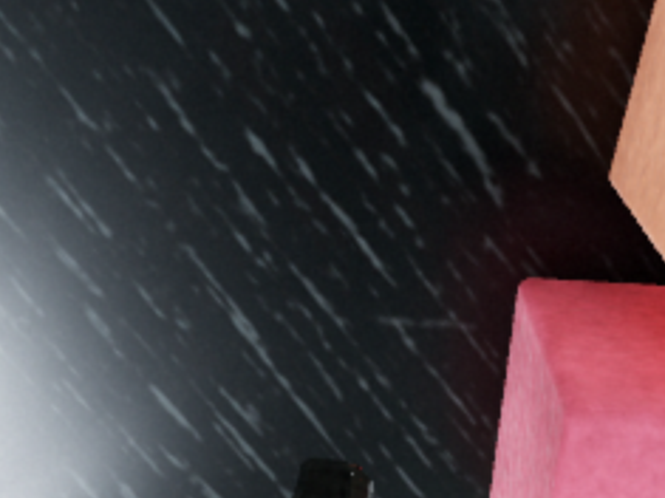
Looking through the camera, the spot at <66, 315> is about 15.2 centimetres away.
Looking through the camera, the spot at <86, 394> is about 15.7 centimetres away.
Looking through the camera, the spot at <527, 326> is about 14.2 centimetres away.
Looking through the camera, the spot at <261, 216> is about 14.7 centimetres away.
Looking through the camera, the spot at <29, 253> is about 14.9 centimetres away.
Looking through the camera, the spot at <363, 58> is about 14.0 centimetres away.
